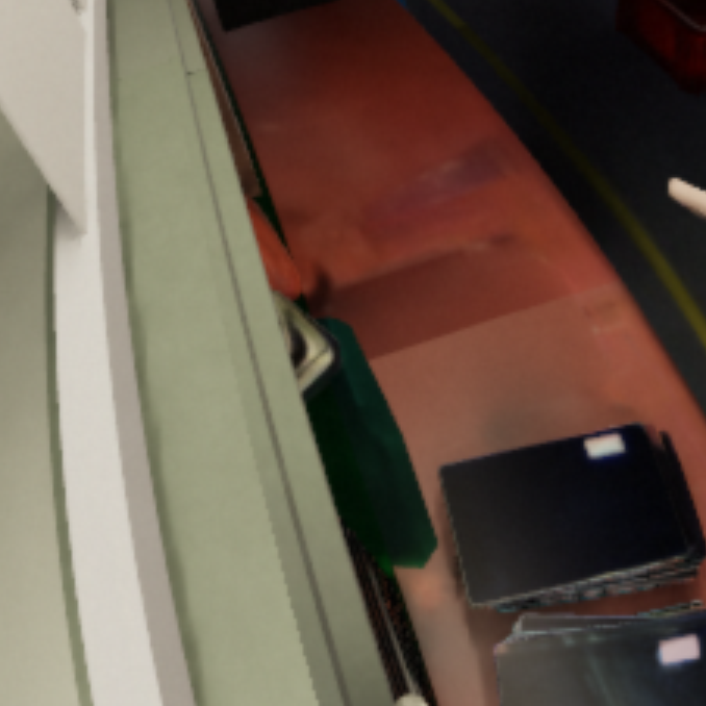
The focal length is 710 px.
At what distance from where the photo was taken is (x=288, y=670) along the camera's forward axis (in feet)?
1.062

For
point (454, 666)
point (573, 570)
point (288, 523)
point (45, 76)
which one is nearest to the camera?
point (45, 76)

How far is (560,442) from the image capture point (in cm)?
70.8

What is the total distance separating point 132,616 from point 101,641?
0.45 inches

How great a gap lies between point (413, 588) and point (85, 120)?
602 millimetres

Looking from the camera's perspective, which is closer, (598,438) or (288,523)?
(288,523)

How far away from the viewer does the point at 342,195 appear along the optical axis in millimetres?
1145

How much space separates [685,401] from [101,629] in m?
0.814

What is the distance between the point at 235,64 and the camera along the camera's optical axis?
1484 mm

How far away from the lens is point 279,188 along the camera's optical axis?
1.185 m

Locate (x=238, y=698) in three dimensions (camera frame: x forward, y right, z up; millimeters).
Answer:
(318, -58, -170)

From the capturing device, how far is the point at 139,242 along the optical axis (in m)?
0.535

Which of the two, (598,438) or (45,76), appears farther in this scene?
(598,438)

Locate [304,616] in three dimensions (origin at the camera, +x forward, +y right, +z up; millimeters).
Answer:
(335, -25, -132)

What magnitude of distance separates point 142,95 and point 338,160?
0.557 m

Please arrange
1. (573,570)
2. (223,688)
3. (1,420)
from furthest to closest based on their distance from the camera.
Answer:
(573,570) → (1,420) → (223,688)

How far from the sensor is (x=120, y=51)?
759mm

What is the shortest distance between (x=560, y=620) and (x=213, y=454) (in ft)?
1.376

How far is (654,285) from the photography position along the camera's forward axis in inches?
69.88

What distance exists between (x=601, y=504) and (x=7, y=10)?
637mm

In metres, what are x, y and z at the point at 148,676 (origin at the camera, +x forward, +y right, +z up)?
(0.161, -0.053, -0.081)

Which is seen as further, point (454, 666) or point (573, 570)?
point (454, 666)

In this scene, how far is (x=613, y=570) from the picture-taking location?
619 mm
